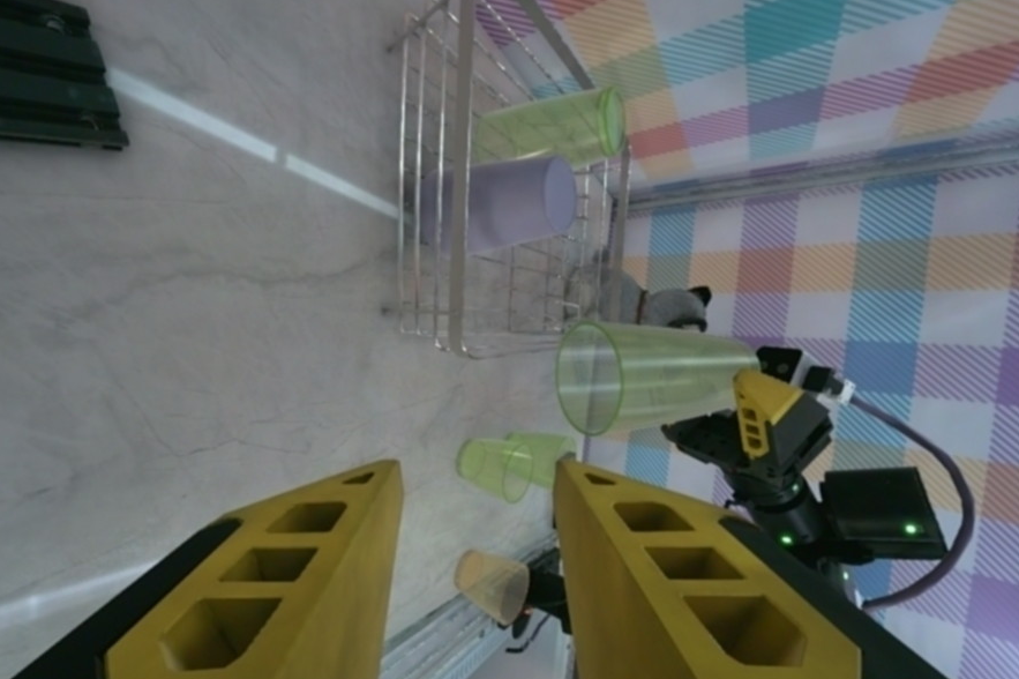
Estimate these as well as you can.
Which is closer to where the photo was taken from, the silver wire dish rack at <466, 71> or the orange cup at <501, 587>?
Looks like the silver wire dish rack.
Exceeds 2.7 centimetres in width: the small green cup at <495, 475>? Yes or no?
yes
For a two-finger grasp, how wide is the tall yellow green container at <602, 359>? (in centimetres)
It measures about 7.2 centimetres.
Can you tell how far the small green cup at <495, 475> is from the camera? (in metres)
About 0.454 metres from the camera.
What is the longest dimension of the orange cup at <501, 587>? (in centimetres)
around 9.9 centimetres
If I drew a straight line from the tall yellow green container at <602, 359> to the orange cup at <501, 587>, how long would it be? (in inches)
My estimate is 12.6 inches.
